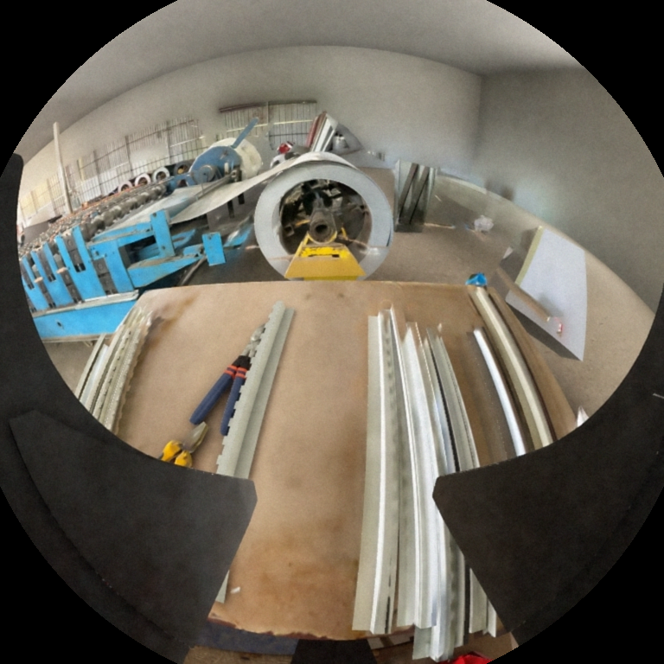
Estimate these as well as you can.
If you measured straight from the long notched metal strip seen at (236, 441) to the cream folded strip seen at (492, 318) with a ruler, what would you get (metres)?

Best guess: 0.609 m.

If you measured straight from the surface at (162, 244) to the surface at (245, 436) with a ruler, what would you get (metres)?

Best guess: 1.153 m.

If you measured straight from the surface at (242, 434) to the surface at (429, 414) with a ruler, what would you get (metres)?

Best guess: 0.282 m.

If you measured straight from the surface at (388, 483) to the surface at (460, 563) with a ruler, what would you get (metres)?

Best guess: 0.153 m.

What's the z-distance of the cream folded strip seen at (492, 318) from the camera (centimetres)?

It's roughly 53.9 cm from the lens.

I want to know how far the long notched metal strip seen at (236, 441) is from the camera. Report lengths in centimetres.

Somewhere near 32.2 cm.

